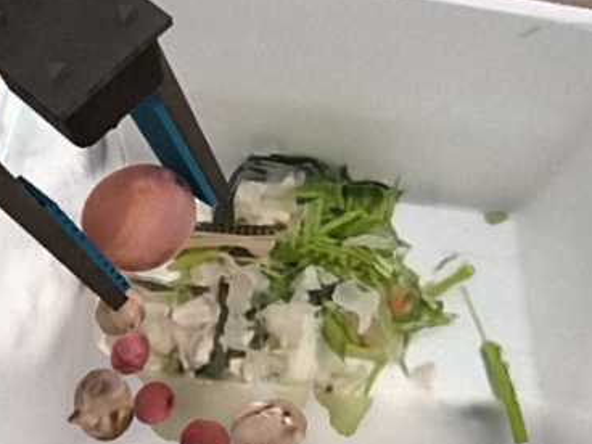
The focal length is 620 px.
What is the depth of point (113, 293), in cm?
19.0
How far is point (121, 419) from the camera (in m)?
0.58
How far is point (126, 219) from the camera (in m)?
0.18
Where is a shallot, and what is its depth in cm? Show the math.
Pixel: (142, 195)
Opposite edges: (103, 178), (178, 253)
Apparent span = √((178 - 103)² + (253 - 178)²) = 106 px
Actual span ≈ 3.3 cm
Distance from the camera = focal length × actual span / apparent span = 620 × 3.3 / 106 = 19.3 cm
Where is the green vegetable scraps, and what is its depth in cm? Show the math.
Pixel: (356, 243)
Opposite edges: (326, 275), (330, 185)
Apparent span = √((330 - 326)² + (275 - 185)²) = 90 px
Actual span ≈ 10.7 cm
Distance from the camera = focal length × actual span / apparent span = 620 × 10.7 / 90 = 73.7 cm
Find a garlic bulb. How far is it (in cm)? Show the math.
Pixel: (263, 420)
Opposite edges: (231, 428), (307, 428)
Apparent span = 307 - 231 = 76 px
Actual span ≈ 7.5 cm
Distance from the camera = focal length × actual span / apparent span = 620 × 7.5 / 76 = 61.2 cm
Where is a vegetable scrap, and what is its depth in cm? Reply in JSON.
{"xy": [298, 348], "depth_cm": 65.7}
